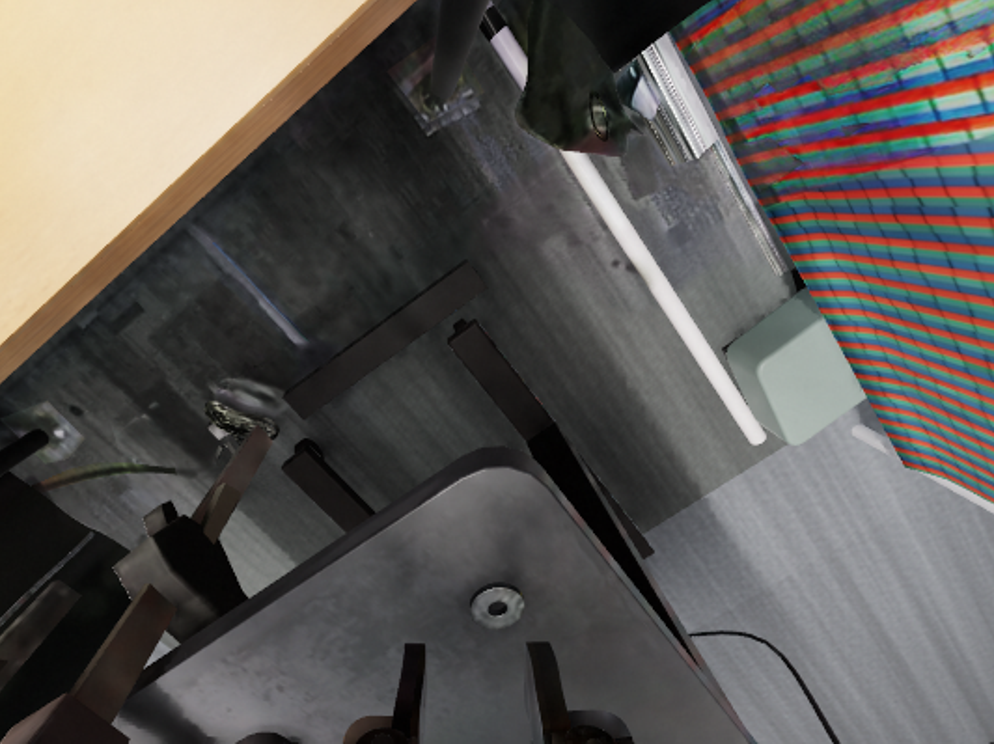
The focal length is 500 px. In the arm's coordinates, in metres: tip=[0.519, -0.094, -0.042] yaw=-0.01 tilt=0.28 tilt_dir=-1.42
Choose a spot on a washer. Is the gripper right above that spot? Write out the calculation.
Washer: at (508, 614)
Where the gripper would land: (466, 586)
Error right in the picture ≈ 0.015 m
Error up in the picture ≈ -0.011 m
Picture right, in the arm's axes = (cos(yaw), sin(yaw)) = (cos(-0.01), sin(-0.01)) = (1.000, -0.010)
Picture up, in the arm's axes = (-sin(yaw), cos(yaw)) = (0.010, 1.000)
Move = error right × picture right + error up × picture up = 0.015 × (1.000, -0.010) + (-0.011) × (0.010, 1.000) = (0.015, -0.011) m
Goal = tip + move = (0.519, -0.094) + (0.015, -0.011) = (0.534, -0.105) m
Length of the move = √(0.015² + (-0.011)²) = 0.019 m
Lined up (within 0.02 m)? 0.019 < 0.02, so yes
